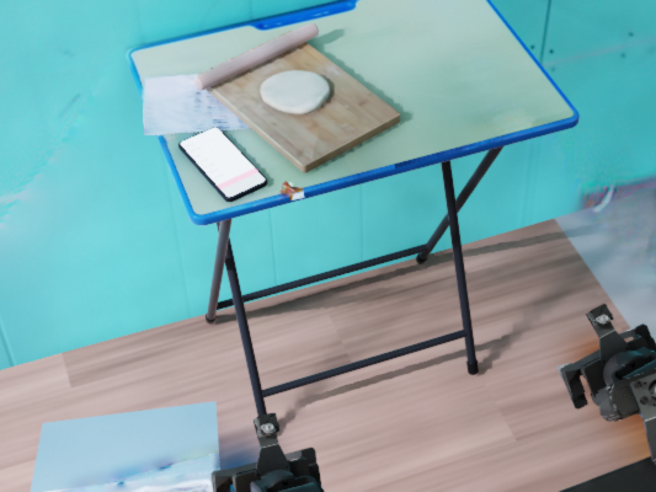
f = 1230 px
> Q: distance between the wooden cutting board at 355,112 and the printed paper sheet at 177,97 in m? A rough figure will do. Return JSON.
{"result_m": 0.3}
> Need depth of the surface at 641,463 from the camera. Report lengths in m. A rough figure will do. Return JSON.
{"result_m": 1.1}
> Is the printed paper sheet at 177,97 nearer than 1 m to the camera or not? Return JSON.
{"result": false}
